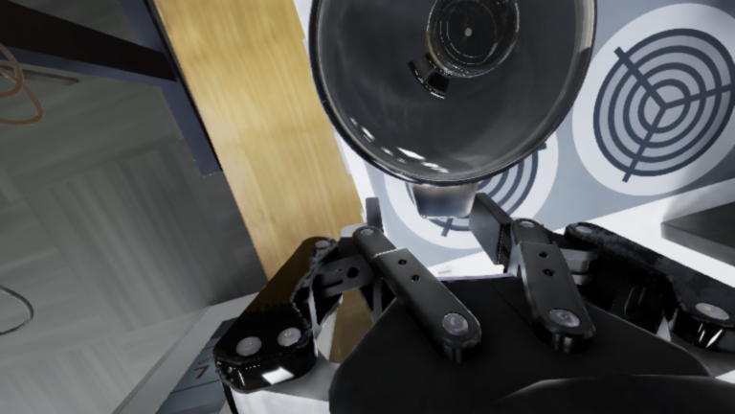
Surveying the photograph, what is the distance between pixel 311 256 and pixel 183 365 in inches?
39.70

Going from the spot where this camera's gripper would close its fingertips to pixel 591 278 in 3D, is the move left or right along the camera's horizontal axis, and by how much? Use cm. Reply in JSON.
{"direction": "right", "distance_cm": 5.9}

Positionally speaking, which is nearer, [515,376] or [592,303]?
[515,376]

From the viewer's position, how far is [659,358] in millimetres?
67

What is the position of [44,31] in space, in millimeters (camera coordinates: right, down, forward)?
(-559, -304, 533)

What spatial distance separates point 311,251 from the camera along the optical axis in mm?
109

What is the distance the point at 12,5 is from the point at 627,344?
2.745ft

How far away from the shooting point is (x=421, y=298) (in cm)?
7.8

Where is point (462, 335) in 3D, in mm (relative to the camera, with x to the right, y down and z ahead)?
(21, 28, 67)

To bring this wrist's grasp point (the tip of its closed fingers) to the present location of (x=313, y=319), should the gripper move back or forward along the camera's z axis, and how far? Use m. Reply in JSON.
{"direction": "back", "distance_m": 0.069}

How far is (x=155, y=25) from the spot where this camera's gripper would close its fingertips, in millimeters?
1051

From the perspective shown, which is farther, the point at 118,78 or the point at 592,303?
the point at 118,78

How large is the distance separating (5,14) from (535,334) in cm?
79.6

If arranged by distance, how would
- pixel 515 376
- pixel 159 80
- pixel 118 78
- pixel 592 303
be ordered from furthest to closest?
pixel 159 80, pixel 118 78, pixel 592 303, pixel 515 376

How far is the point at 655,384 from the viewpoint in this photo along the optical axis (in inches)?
1.38

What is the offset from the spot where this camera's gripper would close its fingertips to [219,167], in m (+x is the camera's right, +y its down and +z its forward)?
(-0.489, -0.125, 0.785)

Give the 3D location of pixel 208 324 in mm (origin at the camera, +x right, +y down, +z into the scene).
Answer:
(-549, 404, 1061)

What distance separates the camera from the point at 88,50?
2.009 feet

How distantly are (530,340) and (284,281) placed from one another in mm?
68

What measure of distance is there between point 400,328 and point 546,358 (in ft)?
0.107

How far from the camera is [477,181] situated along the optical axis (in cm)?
14.8

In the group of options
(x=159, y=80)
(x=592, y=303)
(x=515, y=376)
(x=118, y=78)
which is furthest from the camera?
(x=159, y=80)

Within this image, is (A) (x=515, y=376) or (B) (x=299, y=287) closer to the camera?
(A) (x=515, y=376)

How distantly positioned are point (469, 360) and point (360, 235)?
0.061 metres

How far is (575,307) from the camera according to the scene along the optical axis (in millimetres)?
74

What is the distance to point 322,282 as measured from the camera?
0.118 m

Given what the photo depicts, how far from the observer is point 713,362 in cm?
7.2
